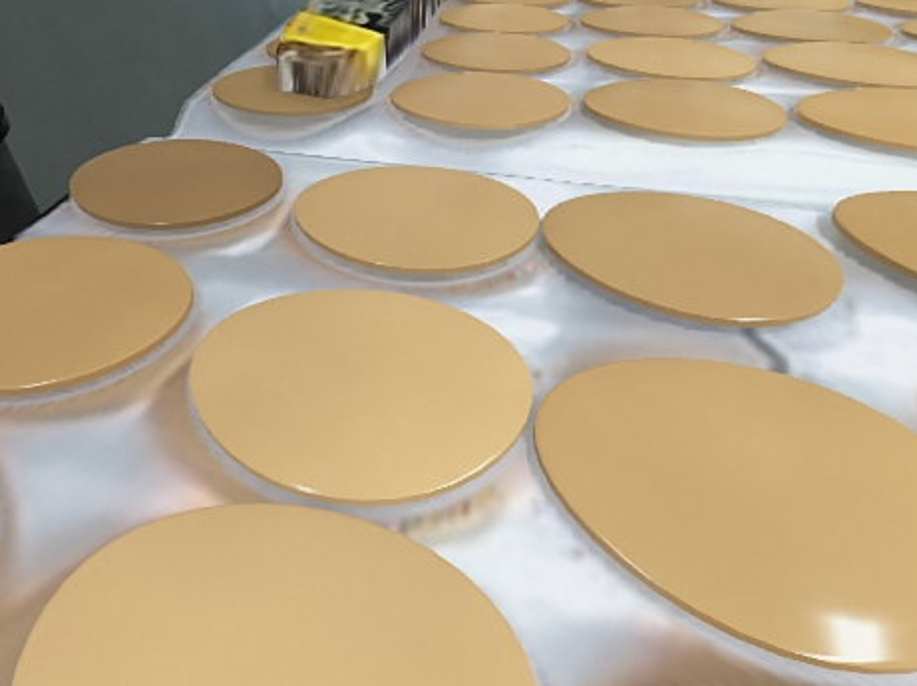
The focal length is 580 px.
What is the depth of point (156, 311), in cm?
9.4
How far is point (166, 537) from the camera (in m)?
0.063
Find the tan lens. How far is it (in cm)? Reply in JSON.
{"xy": [297, 410], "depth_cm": 7.6}
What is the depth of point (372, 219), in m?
0.111
